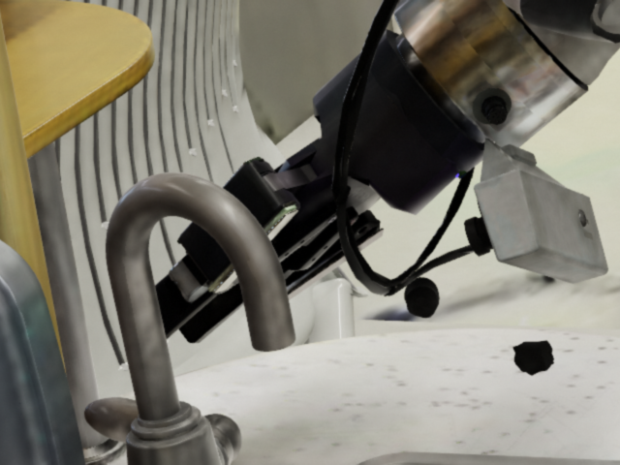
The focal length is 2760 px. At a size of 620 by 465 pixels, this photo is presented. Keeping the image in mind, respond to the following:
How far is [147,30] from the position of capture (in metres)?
1.224

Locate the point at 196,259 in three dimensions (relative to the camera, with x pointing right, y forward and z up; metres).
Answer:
(-0.051, 1.247, -0.012)

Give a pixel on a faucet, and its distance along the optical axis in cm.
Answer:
(262, 294), 116.8 cm

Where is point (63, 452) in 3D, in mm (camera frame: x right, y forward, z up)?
(-54, 605, -48)

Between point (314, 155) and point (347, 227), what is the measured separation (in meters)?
0.036

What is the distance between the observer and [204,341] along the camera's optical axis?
179.3 centimetres

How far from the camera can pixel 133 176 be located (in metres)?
1.781

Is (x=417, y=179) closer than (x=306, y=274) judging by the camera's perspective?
Yes

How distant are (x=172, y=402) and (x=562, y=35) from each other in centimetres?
23.9

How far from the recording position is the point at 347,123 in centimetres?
120.6

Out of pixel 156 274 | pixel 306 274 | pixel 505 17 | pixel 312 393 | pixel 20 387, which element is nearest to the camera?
pixel 20 387

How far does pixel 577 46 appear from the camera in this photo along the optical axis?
1221 mm

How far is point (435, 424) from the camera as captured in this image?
1.387m

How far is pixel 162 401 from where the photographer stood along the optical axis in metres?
1.238

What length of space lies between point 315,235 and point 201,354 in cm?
50.0

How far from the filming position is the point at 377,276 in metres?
1.293

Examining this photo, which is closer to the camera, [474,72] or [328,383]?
[474,72]

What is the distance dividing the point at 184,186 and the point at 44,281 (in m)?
0.524
